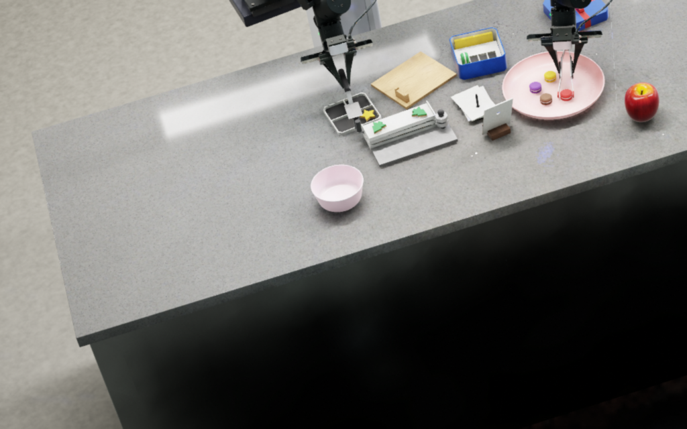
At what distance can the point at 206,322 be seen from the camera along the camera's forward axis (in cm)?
386.2

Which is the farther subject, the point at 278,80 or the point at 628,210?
the point at 278,80

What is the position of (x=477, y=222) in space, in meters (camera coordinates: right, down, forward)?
(0.295, 0.018, 3.854)

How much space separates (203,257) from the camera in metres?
3.879

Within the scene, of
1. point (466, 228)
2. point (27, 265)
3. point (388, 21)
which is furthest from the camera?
point (388, 21)

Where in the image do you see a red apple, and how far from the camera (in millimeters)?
(641,92), 3936 millimeters

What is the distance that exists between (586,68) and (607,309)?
0.580 m

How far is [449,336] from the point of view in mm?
4103

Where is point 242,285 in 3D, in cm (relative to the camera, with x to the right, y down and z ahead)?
(-21.9, 15.5, 379.5)

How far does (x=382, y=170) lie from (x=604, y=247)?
54.4 cm

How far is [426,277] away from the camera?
12.965 ft

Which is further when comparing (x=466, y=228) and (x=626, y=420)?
(x=626, y=420)

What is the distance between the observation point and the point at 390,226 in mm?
3853

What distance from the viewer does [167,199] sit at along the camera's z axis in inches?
158.85

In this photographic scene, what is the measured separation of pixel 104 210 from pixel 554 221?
40.60 inches

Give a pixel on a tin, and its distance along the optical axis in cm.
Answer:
(483, 60), 414.0 cm

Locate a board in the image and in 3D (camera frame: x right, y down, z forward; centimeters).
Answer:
(412, 86), at (16.5, -30.5, 417.1)

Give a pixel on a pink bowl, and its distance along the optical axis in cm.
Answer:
(336, 190), 395.2 cm

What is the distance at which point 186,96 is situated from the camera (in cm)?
429.4

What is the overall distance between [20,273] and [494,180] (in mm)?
1775

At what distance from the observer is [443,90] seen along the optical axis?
415.8 centimetres
